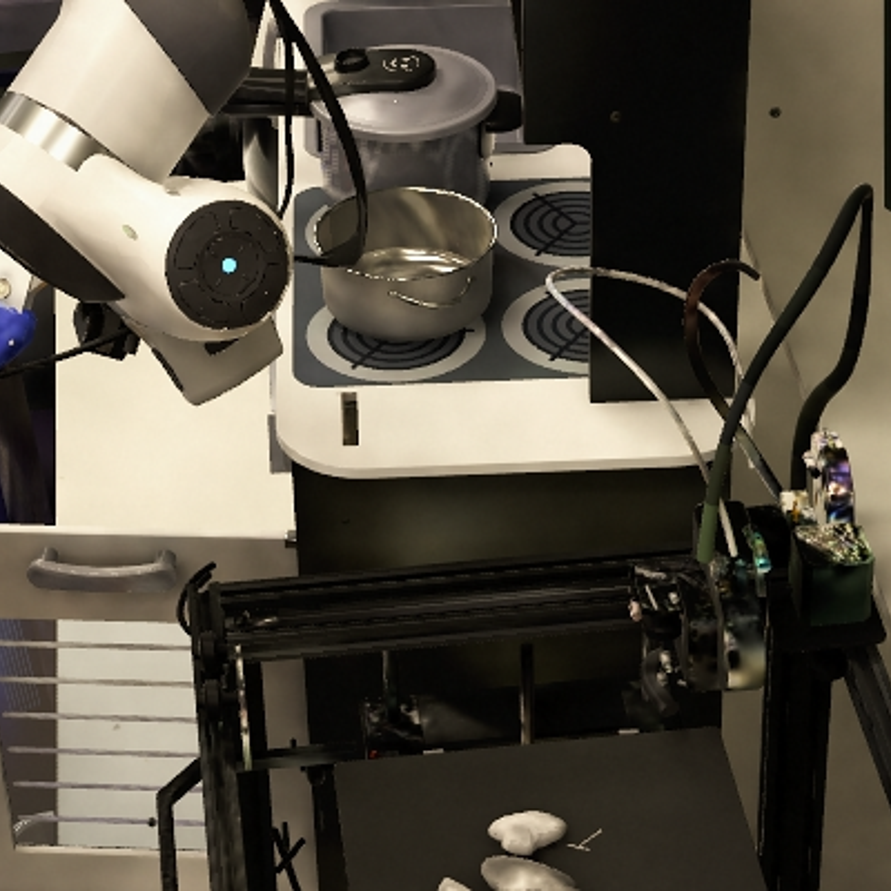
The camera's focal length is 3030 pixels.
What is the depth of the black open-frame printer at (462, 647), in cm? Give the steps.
Actual span: about 40.2 cm
Opposite edges: (191, 647), (877, 647)
Span in pixels = 877 - 191 = 686 px
Distance from the camera = focal length * actual span / span in pixels = 3030 * 40.2 / 686 = 177.6 cm
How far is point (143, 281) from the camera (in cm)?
157.8
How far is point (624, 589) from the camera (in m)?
1.773
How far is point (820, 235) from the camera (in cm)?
218.0
